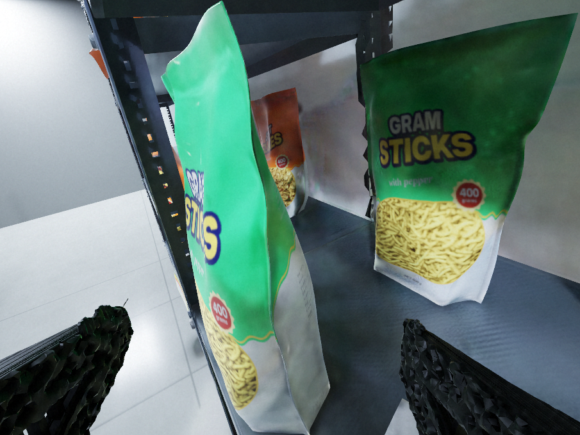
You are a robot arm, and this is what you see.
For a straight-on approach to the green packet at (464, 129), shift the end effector 17 centimetres to the right and 5 centimetres up.
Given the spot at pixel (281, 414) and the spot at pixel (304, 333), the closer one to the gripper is the spot at pixel (304, 333).
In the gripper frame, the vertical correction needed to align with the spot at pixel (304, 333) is 9 centimetres down.
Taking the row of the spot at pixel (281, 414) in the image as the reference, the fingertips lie above it.
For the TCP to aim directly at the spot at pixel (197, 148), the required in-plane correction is 5 centimetres to the left and 4 centimetres up.
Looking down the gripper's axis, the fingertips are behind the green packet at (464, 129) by 18 centimetres.
